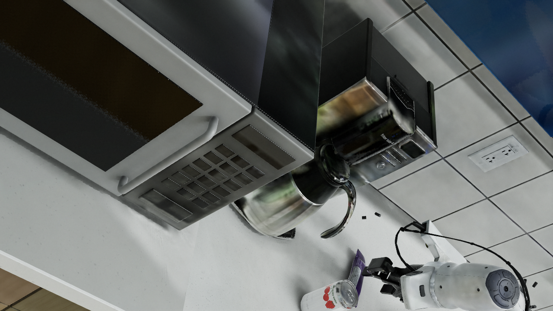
Operator: Estimate the camera's range to pixel (225, 182).
Robot: Its depth is about 1018 mm.
Operator: Depth reading at pixel (291, 30)?
Robot: 1070 mm.
Operator: Guess how far pixel (126, 197) is from the lens.
Robot: Somewhere near 1070 mm.
Operator: Of pixel (535, 193) and pixel (129, 40), which lies nearer to the camera?
Robot: The closer one is pixel (129, 40).
